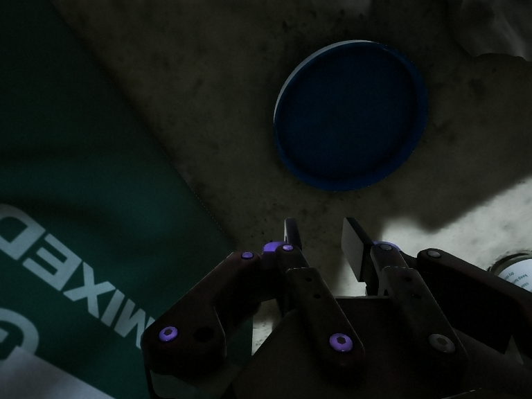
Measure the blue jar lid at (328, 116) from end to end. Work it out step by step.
Physical size ~ 9.7 cm
Edge pixels: (273, 116), (427, 116)
Size in the image = 427 - 273 = 154 px
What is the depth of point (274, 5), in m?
0.152
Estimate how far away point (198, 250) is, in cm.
19.6
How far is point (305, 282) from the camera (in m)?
0.092
